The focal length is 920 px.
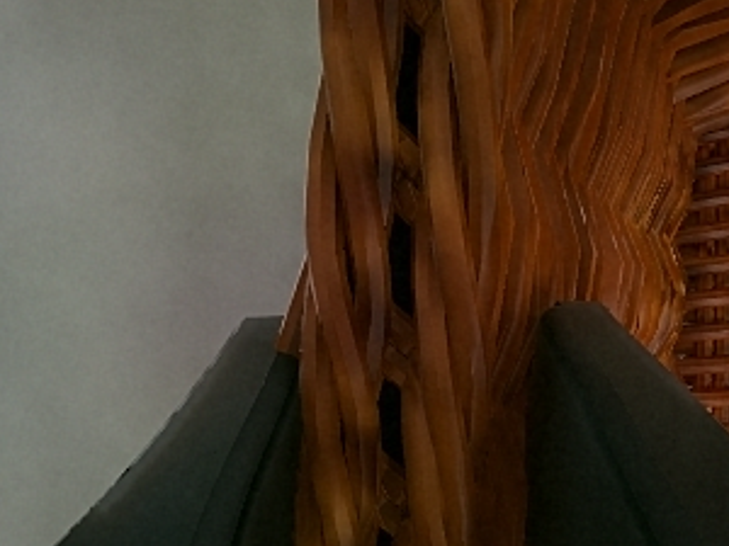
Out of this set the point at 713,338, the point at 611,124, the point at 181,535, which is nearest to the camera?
the point at 181,535

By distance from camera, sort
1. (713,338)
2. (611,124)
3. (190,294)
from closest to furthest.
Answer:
(611,124)
(713,338)
(190,294)

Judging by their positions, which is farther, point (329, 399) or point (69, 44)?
point (69, 44)

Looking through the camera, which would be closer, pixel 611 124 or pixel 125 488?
pixel 125 488

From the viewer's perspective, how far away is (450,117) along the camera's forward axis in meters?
0.068

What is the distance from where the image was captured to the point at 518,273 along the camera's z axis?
77mm

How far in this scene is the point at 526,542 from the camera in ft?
0.277

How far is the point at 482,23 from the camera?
67mm

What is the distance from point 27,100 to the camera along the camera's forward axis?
177 mm

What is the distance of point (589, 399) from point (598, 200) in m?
0.050

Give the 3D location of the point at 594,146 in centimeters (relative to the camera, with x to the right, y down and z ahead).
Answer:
(2.7, -1.5, 10.6)

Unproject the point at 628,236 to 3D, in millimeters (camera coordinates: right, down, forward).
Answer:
(34, -5, 119)

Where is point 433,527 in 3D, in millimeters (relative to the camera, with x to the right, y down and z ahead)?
(5, 19, 68)

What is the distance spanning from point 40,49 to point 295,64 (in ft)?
0.162

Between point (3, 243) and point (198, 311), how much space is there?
0.133 feet

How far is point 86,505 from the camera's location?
0.179 metres

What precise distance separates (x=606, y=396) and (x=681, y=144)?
85 millimetres

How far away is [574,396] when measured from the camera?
67mm

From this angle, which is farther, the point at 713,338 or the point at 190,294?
the point at 190,294

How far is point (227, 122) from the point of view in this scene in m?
0.172

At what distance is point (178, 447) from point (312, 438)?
1.1cm

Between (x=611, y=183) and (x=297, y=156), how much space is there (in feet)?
0.239

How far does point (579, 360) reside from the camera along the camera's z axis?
69 millimetres
